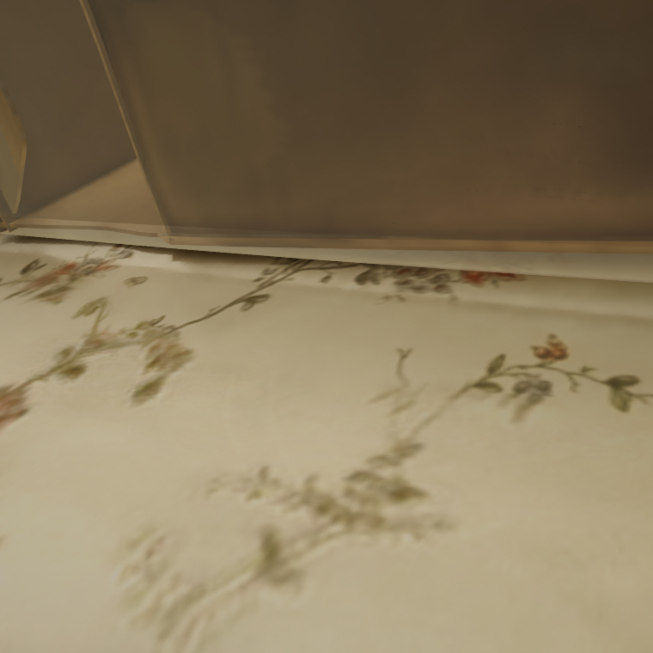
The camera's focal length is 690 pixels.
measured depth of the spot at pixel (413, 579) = 11cm.
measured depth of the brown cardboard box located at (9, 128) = 26cm.
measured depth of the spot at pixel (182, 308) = 22cm.
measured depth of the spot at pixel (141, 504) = 14cm.
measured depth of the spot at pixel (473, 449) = 13cm.
